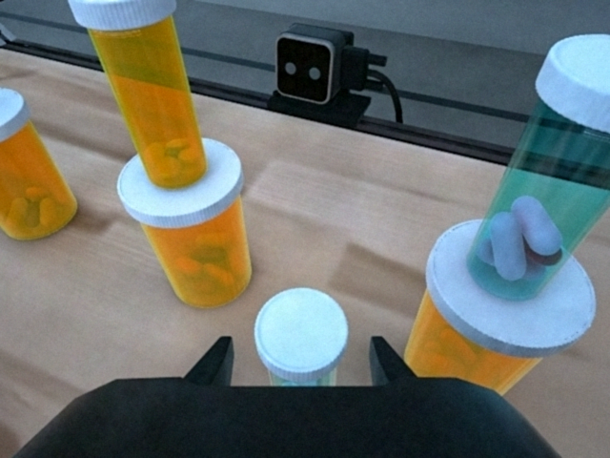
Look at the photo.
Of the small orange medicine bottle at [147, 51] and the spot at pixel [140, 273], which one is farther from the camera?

spot at pixel [140, 273]

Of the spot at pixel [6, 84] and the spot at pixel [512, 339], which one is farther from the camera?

spot at pixel [6, 84]

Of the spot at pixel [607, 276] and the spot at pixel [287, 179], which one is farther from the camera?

spot at pixel [287, 179]

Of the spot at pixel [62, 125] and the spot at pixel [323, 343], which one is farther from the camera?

spot at pixel [62, 125]

